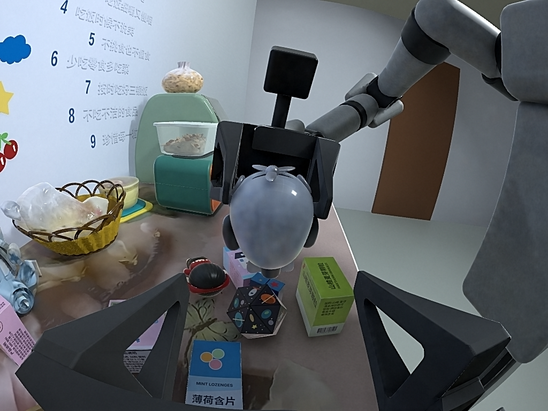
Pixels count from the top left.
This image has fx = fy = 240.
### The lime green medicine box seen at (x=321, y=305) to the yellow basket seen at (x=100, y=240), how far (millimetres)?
370

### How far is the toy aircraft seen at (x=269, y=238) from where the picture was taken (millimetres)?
123

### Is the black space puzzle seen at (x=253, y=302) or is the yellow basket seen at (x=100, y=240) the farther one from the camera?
yellow basket

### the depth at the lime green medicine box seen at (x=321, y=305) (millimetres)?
244

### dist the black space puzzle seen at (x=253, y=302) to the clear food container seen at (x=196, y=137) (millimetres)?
387

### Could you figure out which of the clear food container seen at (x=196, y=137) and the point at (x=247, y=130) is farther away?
clear food container seen at (x=196, y=137)

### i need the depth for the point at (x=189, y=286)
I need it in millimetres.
289

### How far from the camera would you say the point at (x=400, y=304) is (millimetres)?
71

